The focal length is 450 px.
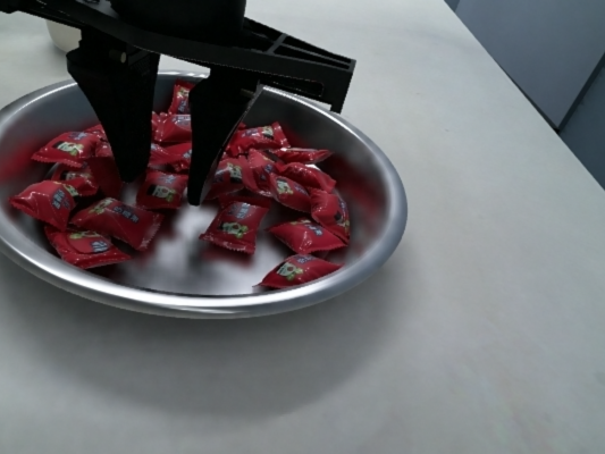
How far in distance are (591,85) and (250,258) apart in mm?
956

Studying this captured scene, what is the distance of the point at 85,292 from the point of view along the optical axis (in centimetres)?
16.3

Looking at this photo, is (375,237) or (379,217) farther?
(379,217)

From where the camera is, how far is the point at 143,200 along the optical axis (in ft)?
0.825

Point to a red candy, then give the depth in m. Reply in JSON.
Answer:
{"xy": [169, 194], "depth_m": 0.252}

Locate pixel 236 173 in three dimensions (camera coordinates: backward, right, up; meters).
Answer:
(-0.277, -0.041, 0.033)

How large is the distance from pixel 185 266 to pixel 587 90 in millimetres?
989

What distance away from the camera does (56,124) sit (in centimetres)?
27.2

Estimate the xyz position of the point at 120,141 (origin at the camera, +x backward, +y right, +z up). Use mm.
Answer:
(-224, -92, 43)

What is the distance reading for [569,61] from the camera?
998mm

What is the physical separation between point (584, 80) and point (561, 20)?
21.8 centimetres

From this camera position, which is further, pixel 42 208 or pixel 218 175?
pixel 218 175

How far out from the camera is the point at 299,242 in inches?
9.52

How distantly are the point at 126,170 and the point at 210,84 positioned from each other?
0.073m

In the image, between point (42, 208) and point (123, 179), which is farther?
point (123, 179)

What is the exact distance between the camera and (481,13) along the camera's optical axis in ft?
5.063

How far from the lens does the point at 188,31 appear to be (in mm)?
177

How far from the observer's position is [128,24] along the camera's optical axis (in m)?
0.172
